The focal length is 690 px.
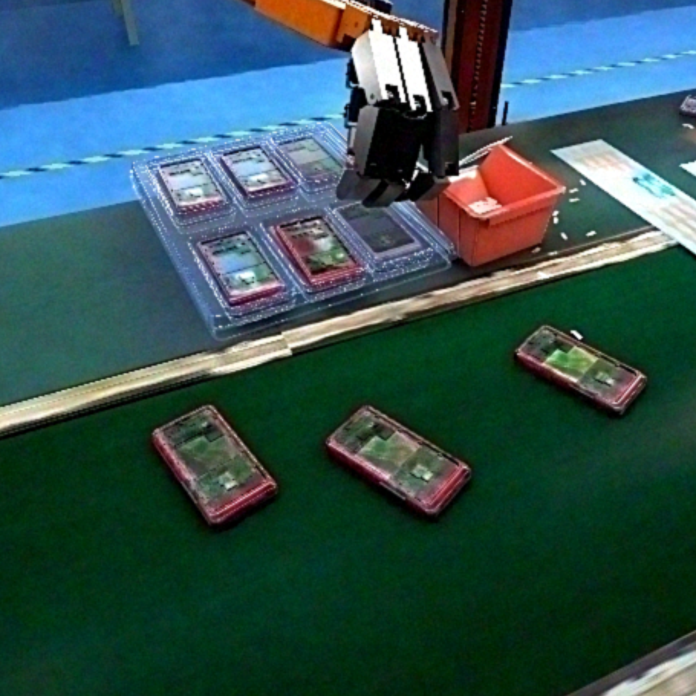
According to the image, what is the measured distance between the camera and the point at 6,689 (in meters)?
0.483

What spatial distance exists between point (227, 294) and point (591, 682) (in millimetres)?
487

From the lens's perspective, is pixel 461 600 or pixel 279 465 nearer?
pixel 461 600

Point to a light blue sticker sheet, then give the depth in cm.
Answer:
[678, 208], 92.0 cm

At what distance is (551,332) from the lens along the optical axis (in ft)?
2.415

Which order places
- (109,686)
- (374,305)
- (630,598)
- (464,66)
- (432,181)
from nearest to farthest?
(109,686) → (630,598) → (432,181) → (374,305) → (464,66)

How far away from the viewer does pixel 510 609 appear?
0.517m

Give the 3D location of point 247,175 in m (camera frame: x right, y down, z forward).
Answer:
(-0.132, -0.226, 0.915)

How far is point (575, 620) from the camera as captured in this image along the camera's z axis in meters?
0.510

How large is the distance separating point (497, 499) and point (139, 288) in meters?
0.472

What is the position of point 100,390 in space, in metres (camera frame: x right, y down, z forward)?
(-0.243, 0.042, 0.686)

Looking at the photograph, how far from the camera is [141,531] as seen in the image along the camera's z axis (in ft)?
1.883

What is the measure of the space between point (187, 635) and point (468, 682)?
0.677ft

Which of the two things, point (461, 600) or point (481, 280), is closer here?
point (461, 600)

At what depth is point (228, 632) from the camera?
20.04 inches

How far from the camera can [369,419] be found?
64.8cm

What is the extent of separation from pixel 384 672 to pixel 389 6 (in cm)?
66.8

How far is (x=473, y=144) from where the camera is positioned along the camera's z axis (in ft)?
3.491
